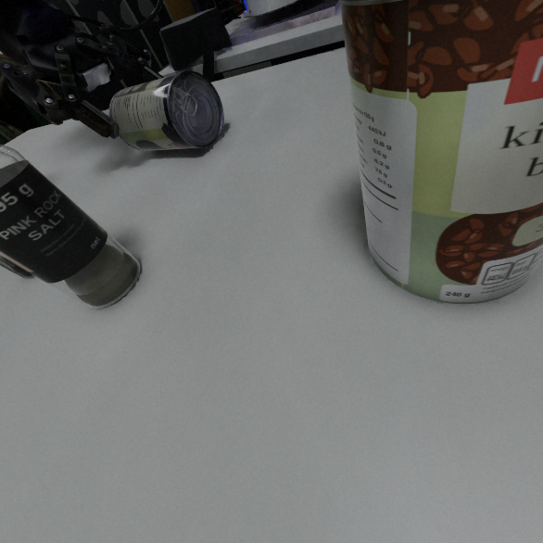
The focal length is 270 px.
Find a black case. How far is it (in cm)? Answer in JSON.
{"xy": [188, 31], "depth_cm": 53.8}
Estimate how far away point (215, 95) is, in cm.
30.3
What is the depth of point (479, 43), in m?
0.050
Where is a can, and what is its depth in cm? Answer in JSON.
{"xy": [138, 117], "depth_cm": 28.0}
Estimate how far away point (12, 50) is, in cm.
27.0
